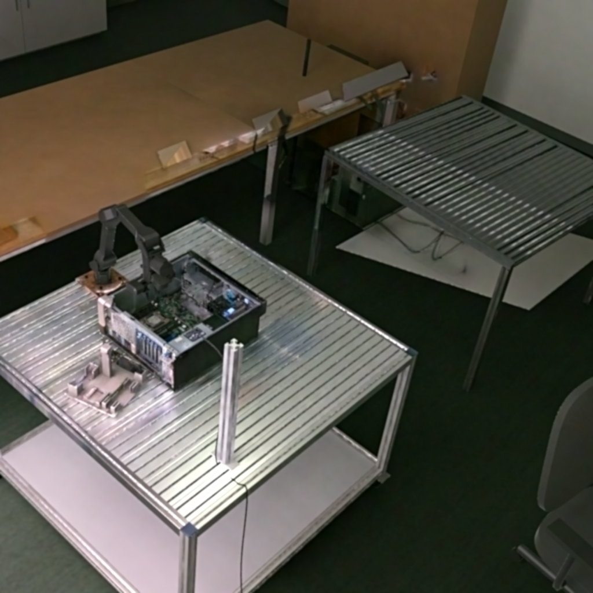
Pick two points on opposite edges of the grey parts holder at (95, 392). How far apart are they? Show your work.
True span ≈ 21.0 cm
Edges: (86, 365), (128, 403)
Span in the image = √((128 − 86)² + (403 − 365)²) = 57 px
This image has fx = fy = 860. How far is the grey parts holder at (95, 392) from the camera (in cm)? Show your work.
Depth = focal length × true span / span in the image = 860 × 21.0 / 57 = 316.8 cm
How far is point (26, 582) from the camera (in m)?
3.31
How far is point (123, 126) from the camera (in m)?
4.58
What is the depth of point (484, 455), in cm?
405.8
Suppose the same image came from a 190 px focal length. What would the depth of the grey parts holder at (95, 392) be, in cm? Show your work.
Depth = focal length × true span / span in the image = 190 × 21.0 / 57 = 70.0 cm
